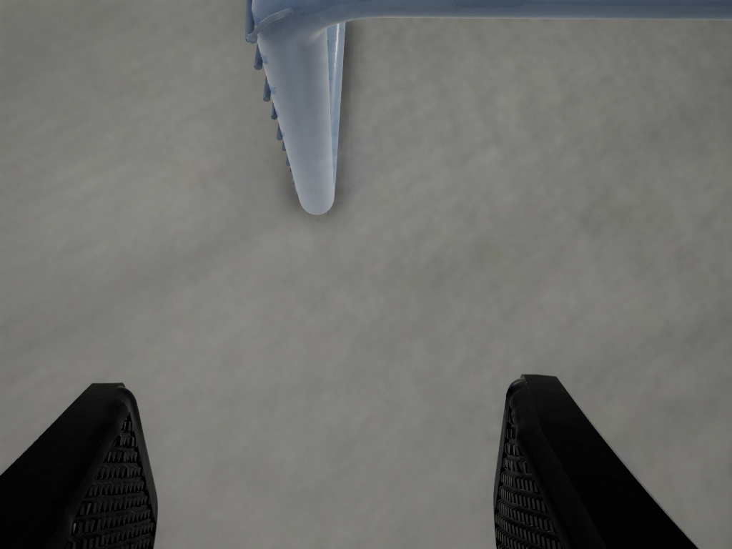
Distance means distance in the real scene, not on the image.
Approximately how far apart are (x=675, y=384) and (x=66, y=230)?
6.06 inches

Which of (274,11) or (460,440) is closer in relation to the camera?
(274,11)

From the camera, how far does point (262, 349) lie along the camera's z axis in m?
0.19

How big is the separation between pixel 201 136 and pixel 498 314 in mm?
85

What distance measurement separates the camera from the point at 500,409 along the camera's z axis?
0.20m

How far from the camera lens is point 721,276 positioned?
0.20 m

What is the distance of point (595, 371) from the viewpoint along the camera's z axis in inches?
7.75

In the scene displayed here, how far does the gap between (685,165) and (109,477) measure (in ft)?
0.55

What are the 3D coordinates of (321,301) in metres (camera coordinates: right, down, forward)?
(-0.011, 0.007, 0.196)

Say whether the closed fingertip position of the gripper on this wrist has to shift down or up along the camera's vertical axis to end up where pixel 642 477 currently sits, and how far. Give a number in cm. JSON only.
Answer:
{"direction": "down", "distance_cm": 2.9}

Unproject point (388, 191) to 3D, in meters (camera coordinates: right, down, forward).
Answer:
(0.006, -0.020, 0.198)

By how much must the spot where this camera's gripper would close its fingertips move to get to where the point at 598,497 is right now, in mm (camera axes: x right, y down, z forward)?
(26, 0, -26)

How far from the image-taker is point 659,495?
196 mm

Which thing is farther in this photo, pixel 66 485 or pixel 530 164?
pixel 530 164

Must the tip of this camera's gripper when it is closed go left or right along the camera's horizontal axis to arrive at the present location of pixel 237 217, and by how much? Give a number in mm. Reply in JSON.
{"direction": "left", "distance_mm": 27}

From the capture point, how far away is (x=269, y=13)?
8.0 cm

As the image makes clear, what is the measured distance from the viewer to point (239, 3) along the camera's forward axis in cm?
19.9

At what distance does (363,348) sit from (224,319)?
0.03 meters

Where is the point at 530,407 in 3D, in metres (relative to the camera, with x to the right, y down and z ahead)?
(0.018, 0.014, 0.086)

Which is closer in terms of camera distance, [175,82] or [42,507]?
[42,507]

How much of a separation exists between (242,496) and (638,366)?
102mm

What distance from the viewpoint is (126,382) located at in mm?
193

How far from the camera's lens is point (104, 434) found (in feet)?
0.27

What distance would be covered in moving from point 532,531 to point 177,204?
5.44 inches

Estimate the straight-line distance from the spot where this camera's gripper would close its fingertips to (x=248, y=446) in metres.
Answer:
0.10
